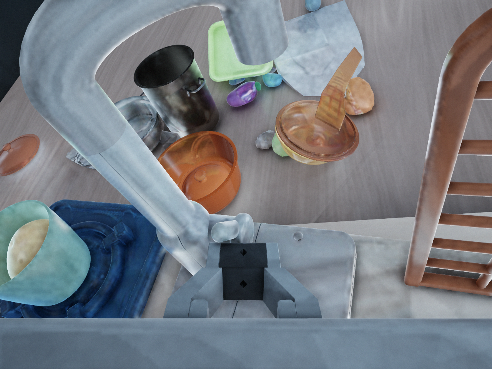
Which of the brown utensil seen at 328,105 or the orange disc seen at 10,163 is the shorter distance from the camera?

the brown utensil

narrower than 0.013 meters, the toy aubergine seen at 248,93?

no

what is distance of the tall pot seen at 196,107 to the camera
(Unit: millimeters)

398 millimeters

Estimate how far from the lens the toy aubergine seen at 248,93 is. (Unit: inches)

17.0 inches

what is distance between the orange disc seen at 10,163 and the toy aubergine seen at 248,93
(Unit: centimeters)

36.2 centimeters

